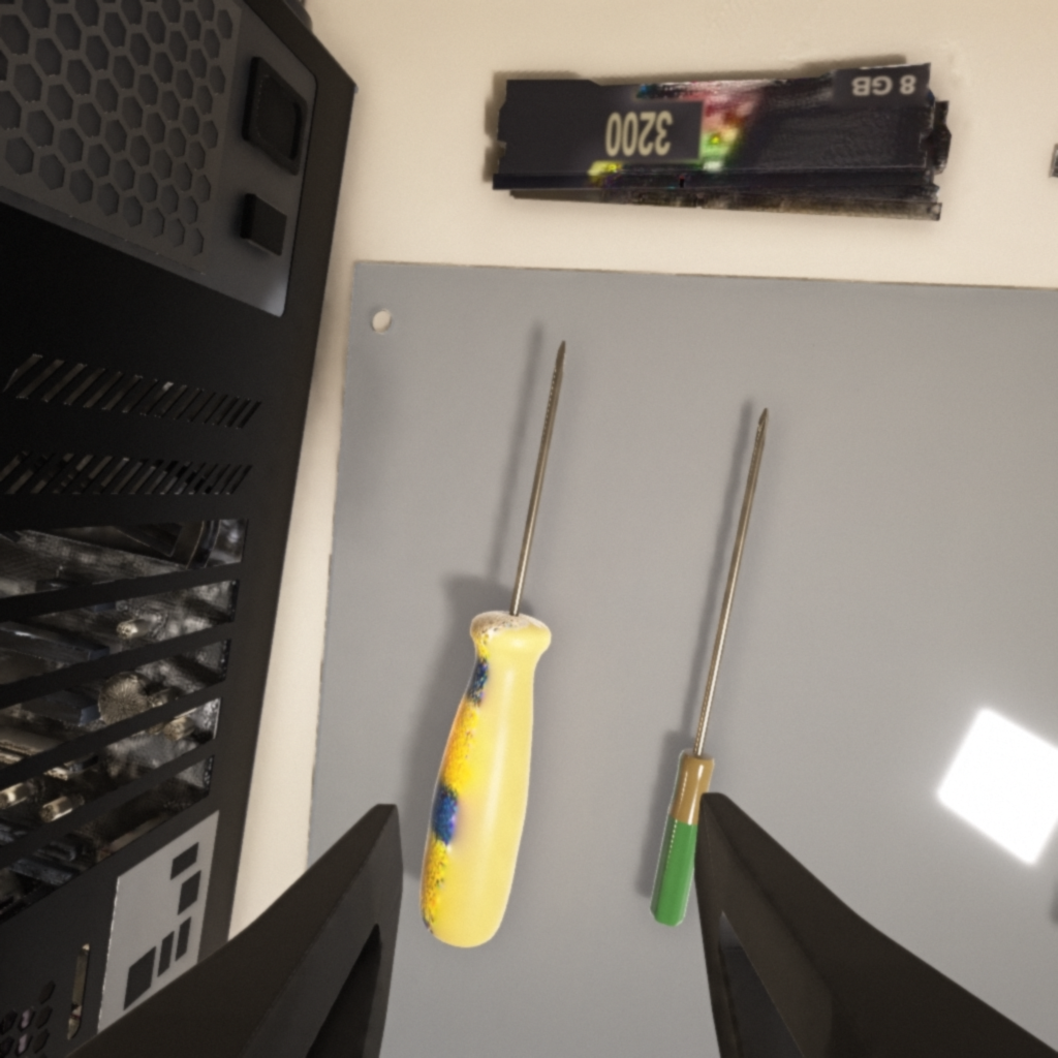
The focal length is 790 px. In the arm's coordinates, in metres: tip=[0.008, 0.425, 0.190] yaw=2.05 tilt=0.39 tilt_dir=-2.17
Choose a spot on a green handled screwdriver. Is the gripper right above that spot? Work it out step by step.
Green handled screwdriver: at (681, 826)
Where the gripper would land: (637, 630)
Offset right in the picture ≈ 0.015 m
Offset up in the picture ≈ -0.061 m
Picture right, in the arm's axes = (cos(yaw), sin(yaw)) = (cos(2.05), sin(2.05)) = (-0.461, 0.887)
Picture up, in the arm's axes = (-sin(yaw), cos(yaw)) = (-0.887, -0.461)
Move = offset right × picture right + offset up × picture up = 0.015 × (-0.461, 0.887) + (-0.061) × (-0.887, -0.461) = (0.047, 0.041) m
Target = tip + move = (0.008, 0.425) + (0.047, 0.041) = (0.055, 0.466) m
Distance to move = √(0.047² + 0.041²) = 0.062 m
Lined up (within 0.02 m)? 0.062 ≥ 0.02, so no
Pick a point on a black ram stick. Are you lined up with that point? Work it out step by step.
Black ram stick: at (660, 121)
Where the gripper would land: (637, 630)
Offset right in the picture ≈ 0.006 m
Offset up in the picture ≈ 0.160 m
Picture right, in the arm's axes = (cos(yaw), sin(yaw)) = (cos(2.05), sin(2.05)) = (-0.461, 0.887)
Picture up, in the arm's axes = (-sin(yaw), cos(yaw)) = (-0.887, -0.461)
Move = offset right × picture right + offset up × picture up = 0.006 × (-0.461, 0.887) + 0.160 × (-0.887, -0.461) = (-0.145, -0.068) m
Target = tip + move = (0.008, 0.425) + (-0.145, -0.068) = (-0.137, 0.357) m
Distance to move = √((-0.145)² + (-0.068)²) = 0.160 m
Lined up (within 0.02 m)? 0.160 ≥ 0.02, so no
